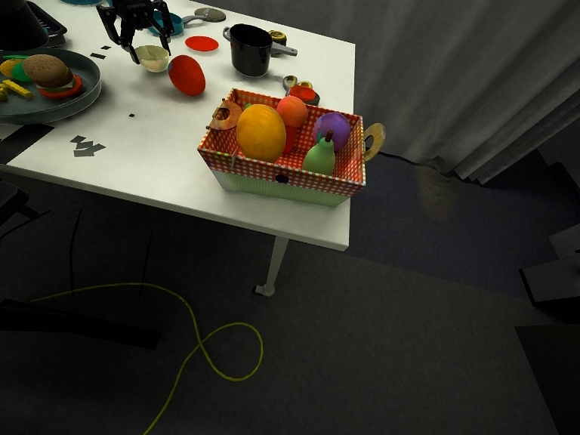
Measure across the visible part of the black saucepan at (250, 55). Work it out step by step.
Actual size ≈ 13.5 cm
Edges: (240, 73), (266, 31)
Size in the image = √((266 - 240)² + (73 - 31)²) = 49 px
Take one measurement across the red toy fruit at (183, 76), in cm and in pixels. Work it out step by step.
Actual size ≈ 7.5 cm
Edges: (172, 83), (201, 68)
Size in the image = √((201 - 172)² + (83 - 68)²) = 33 px
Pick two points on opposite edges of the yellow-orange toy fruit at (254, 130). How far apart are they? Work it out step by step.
Actual size ≈ 8.1 cm
Edges: (236, 127), (286, 137)
Size in the image = √((286 - 236)² + (137 - 127)²) = 51 px
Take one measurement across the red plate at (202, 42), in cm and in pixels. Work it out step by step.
Actual size ≈ 9.8 cm
Edges: (185, 43), (218, 43)
Size in the image = 218 - 185 = 33 px
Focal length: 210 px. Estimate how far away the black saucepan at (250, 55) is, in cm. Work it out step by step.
Depth = focal length × actual size / size in the image = 210 × 13.5 / 49 = 57.9 cm
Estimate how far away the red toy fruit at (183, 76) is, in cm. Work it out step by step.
Depth = focal length × actual size / size in the image = 210 × 7.5 / 33 = 47.7 cm
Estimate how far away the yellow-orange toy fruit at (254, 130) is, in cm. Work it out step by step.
Depth = focal length × actual size / size in the image = 210 × 8.1 / 51 = 33.4 cm
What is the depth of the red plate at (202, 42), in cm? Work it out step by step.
Depth = focal length × actual size / size in the image = 210 × 9.8 / 33 = 62.4 cm
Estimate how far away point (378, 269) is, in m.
1.205
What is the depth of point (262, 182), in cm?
35.7
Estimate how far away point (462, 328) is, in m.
1.106
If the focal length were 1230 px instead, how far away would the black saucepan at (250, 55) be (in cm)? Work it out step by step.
Depth = focal length × actual size / size in the image = 1230 × 13.5 / 49 = 338.9 cm
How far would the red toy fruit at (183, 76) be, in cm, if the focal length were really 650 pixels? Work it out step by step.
Depth = focal length × actual size / size in the image = 650 × 7.5 / 33 = 147.7 cm
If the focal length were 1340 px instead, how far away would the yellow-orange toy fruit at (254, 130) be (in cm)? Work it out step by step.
Depth = focal length × actual size / size in the image = 1340 × 8.1 / 51 = 212.8 cm
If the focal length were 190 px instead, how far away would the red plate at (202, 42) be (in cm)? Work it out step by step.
Depth = focal length × actual size / size in the image = 190 × 9.8 / 33 = 56.4 cm
